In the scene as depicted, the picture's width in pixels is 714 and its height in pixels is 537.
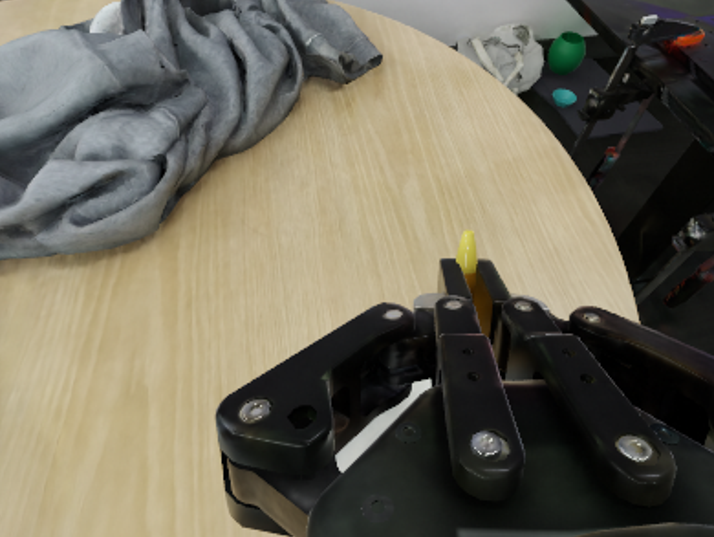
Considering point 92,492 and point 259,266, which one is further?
point 259,266

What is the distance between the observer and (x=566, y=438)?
3.13 inches

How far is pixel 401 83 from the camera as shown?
1.577 ft

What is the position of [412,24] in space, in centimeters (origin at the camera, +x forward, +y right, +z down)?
(155.1, 23.0, -95.5)

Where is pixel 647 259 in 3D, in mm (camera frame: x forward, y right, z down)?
(569, 430, -14)

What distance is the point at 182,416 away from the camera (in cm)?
29.7

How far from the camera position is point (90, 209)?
34.0 centimetres

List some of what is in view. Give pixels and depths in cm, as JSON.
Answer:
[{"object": "green pot", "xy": [570, 57], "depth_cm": 158.4}]

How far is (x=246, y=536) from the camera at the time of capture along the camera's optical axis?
10.25 inches

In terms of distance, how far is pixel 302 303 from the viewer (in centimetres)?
33.6

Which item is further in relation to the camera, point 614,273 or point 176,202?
point 176,202

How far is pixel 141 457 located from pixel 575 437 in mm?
282

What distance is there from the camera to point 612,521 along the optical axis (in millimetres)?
64

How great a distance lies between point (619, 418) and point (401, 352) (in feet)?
0.187

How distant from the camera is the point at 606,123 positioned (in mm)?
1508

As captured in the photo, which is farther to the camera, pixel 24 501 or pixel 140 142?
pixel 140 142

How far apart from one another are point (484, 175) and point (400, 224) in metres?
0.107

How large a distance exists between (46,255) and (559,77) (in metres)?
1.915
